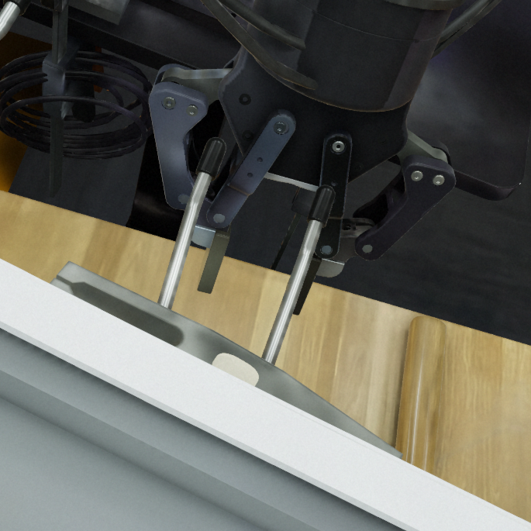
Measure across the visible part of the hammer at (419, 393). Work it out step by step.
True span ≈ 2.9 cm
Edges: (401, 392), (440, 396)
Span in pixels = √((440 − 401)² + (396 − 392)²) = 39 px
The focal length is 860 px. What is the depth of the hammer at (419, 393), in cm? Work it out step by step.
Distance from the camera = focal length × true span / span in pixels = 860 × 2.9 / 39 = 63.9 cm
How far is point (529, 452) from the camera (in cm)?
64.8
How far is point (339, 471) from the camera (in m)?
0.151
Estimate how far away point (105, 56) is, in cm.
75.6
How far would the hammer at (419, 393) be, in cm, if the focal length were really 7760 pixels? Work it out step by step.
Distance from the camera = focal length × true span / span in pixels = 7760 × 2.9 / 39 = 577.0 cm
